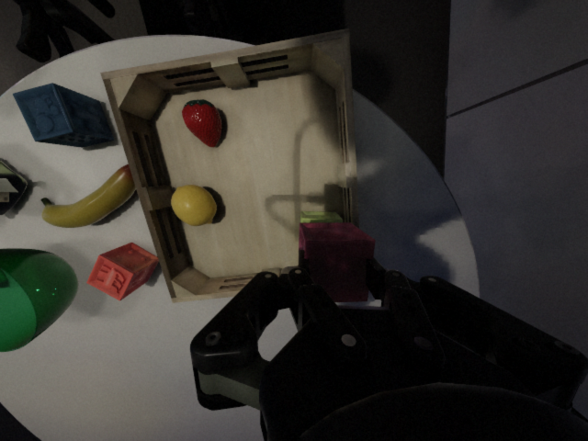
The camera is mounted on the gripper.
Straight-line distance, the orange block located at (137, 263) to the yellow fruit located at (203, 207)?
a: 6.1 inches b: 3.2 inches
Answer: a
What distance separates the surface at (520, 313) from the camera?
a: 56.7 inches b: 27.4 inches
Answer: b
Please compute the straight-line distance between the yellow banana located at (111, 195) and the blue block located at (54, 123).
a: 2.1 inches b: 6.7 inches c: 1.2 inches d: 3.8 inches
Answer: d
